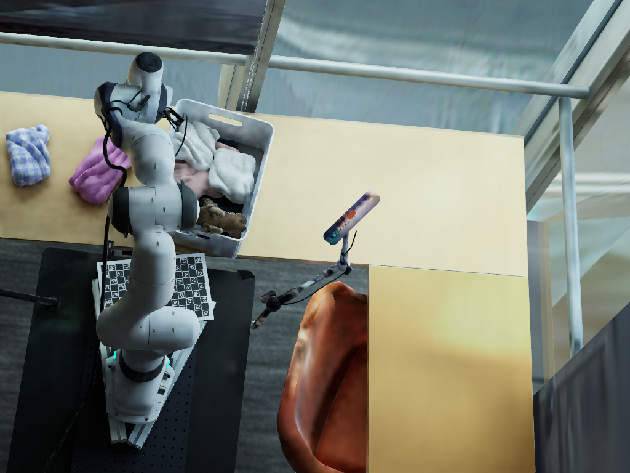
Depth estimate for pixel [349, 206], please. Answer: ~4.58 metres.
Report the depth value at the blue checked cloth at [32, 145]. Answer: ~4.43 metres.
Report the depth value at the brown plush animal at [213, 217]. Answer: ~4.31 metres.
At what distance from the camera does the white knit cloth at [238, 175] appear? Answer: ~4.43 metres.
